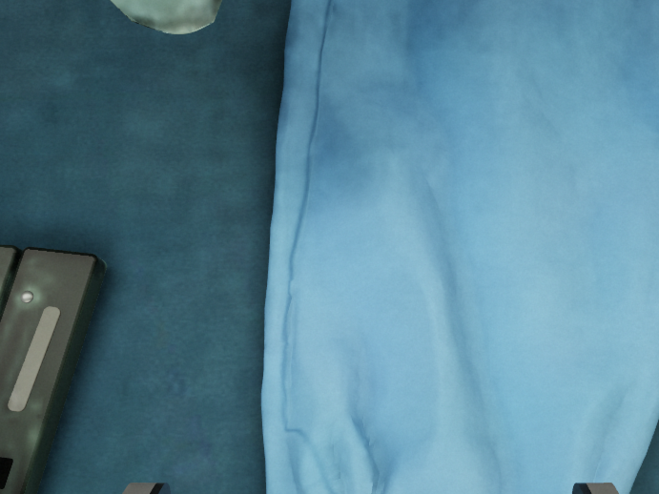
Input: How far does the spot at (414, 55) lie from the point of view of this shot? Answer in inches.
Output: Approximately 14.6 in.
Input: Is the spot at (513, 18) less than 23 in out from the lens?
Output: Yes.
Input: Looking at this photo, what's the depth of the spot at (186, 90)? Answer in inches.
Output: Approximately 15.1 in.
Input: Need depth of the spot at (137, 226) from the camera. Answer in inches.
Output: Approximately 14.5 in.
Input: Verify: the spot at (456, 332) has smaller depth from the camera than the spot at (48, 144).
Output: Yes.
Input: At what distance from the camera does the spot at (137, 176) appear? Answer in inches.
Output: Approximately 14.7 in.
